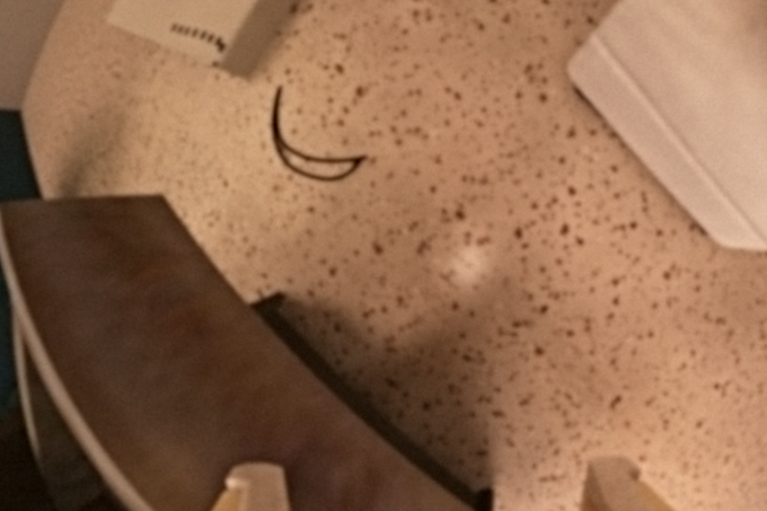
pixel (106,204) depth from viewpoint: 147 mm
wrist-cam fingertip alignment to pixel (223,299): left by 117 mm, up by 71 mm
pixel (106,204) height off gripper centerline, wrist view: up by 125 mm
